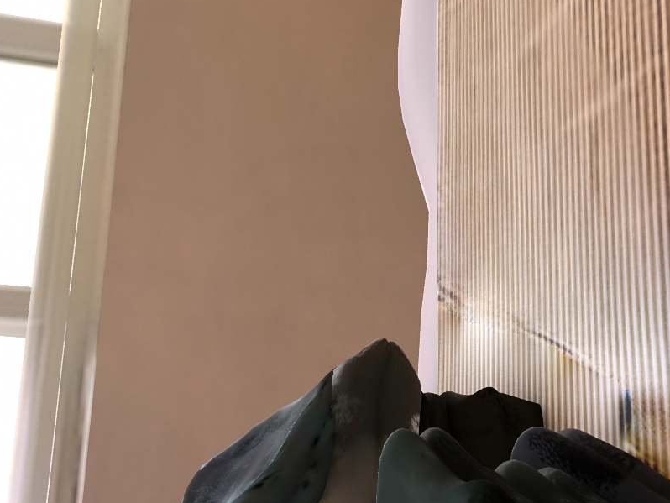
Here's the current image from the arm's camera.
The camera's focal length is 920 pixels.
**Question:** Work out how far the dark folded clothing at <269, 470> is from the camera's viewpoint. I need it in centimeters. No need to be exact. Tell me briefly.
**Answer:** Maybe 54 cm.

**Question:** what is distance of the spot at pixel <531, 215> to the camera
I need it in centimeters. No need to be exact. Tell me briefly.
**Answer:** Roughly 63 cm from the viewpoint.

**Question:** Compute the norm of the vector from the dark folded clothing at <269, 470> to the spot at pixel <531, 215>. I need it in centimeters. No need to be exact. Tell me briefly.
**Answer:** They're about 25 cm apart.

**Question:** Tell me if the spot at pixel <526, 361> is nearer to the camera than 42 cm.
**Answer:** No

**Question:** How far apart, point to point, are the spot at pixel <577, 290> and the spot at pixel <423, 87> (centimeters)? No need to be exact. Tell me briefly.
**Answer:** That's roughly 33 cm.

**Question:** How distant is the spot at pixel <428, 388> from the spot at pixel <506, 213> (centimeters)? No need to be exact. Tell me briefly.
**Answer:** About 19 cm.

